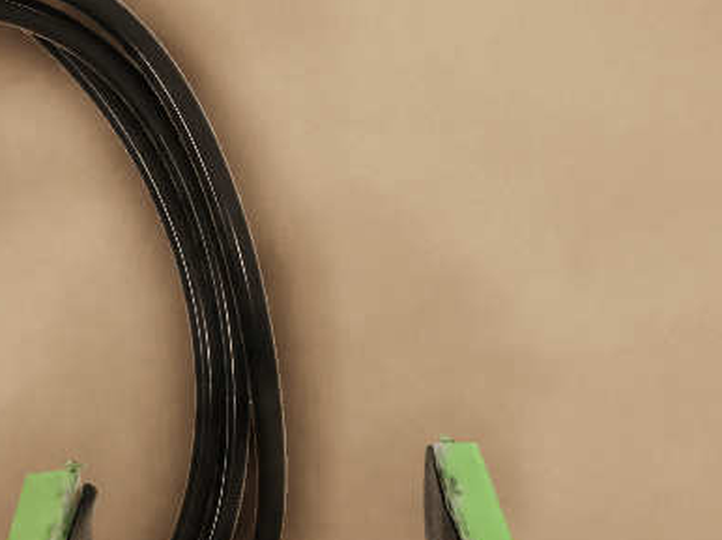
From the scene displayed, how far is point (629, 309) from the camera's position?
0.689ft

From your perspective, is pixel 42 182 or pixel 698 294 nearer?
pixel 42 182

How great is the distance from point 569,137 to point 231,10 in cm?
8.0

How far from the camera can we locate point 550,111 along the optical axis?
0.203m

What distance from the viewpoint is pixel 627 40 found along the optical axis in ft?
0.666

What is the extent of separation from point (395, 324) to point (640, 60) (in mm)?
80

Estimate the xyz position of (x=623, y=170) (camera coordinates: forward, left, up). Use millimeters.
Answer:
(206, -59, 22)

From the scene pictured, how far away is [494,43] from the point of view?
199 mm

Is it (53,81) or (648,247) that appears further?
(648,247)

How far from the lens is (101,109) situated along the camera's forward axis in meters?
0.181

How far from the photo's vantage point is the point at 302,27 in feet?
0.636

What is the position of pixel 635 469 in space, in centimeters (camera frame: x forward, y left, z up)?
(21.4, -6.4, -4.7)

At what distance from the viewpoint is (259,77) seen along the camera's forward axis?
0.194 meters

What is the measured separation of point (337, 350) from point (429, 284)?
0.083 ft

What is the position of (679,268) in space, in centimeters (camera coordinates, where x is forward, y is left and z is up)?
(21.0, -7.3, 0.0)

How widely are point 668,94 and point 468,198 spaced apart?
5.1 cm

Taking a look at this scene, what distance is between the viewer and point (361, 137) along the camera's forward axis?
7.79 inches

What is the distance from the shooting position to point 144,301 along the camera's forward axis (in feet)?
0.643

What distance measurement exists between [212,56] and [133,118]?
0.023m

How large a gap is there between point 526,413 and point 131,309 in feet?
0.304

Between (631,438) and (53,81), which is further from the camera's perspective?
(631,438)
